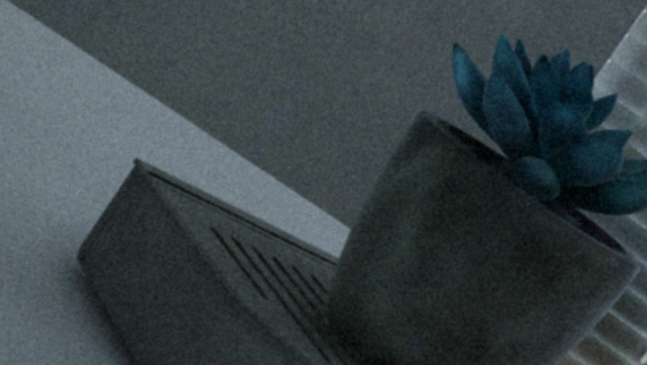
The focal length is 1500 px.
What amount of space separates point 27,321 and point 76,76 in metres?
0.264

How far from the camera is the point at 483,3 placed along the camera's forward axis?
1.002 meters

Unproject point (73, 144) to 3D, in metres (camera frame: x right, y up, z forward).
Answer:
(-0.078, 0.012, 0.473)

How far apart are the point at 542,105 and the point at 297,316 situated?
0.071 metres

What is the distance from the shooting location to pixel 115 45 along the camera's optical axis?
3.331 ft

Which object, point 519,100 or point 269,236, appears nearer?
point 519,100

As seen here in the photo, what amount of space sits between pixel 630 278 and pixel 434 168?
51 mm

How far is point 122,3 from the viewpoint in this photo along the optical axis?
1.011 m

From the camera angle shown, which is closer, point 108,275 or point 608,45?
point 108,275

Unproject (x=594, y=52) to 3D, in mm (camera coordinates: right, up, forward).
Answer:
(182, 87, 1004)

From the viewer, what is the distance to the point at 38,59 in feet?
1.822

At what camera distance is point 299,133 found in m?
1.020

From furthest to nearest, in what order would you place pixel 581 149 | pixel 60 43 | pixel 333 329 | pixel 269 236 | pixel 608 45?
pixel 608 45, pixel 60 43, pixel 269 236, pixel 333 329, pixel 581 149

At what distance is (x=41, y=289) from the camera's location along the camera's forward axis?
0.337 metres

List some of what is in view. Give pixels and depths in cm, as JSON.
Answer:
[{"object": "blue succulent", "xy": [489, 289], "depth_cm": 31.3}]

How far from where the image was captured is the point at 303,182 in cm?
102.5

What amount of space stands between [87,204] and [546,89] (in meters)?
0.152

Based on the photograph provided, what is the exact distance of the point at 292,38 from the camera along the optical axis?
39.77 inches
